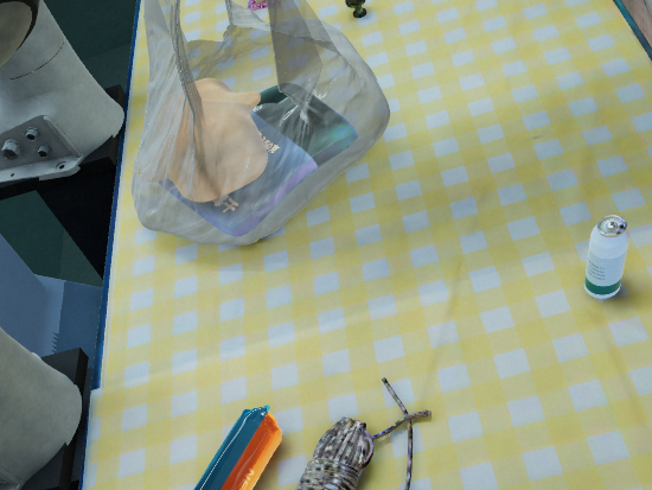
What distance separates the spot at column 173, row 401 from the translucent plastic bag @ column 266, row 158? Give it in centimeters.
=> 27
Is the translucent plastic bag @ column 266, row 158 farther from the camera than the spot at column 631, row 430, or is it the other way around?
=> translucent plastic bag @ column 266, row 158
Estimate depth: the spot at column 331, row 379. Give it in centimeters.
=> 85
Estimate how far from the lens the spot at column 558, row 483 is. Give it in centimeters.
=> 71
